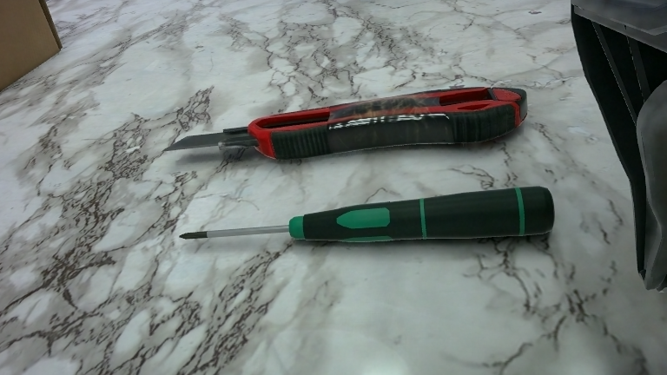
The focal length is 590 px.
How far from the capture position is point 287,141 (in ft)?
0.974

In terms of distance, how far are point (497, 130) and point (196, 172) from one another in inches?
6.10

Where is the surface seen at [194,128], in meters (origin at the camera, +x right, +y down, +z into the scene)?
(-0.084, -0.036, 0.356)

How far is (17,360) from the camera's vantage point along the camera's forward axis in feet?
0.677

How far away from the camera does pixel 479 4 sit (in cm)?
49.8

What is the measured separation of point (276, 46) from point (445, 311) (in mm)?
327

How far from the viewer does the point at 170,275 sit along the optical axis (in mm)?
236

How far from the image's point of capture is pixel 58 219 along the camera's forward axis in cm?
28.6

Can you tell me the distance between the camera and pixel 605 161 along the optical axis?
266 mm

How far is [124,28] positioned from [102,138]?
27.2 centimetres

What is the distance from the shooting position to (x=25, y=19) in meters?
0.498

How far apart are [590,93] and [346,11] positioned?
269mm

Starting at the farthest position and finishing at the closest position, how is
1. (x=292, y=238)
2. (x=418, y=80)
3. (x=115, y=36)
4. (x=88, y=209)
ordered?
(x=115, y=36), (x=418, y=80), (x=88, y=209), (x=292, y=238)

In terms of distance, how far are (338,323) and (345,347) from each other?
1.2 centimetres

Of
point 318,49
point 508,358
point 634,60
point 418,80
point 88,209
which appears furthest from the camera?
point 318,49

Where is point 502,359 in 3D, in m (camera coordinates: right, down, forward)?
(0.052, 0.053, 0.179)

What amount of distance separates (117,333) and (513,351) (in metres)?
0.137

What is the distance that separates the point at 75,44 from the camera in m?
0.561

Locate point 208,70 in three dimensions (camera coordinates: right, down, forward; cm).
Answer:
(-9.5, -8.9, 44.5)

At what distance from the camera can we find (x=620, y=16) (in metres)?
0.099

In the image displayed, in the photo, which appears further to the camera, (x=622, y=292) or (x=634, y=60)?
(x=622, y=292)

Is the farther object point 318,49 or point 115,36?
point 115,36
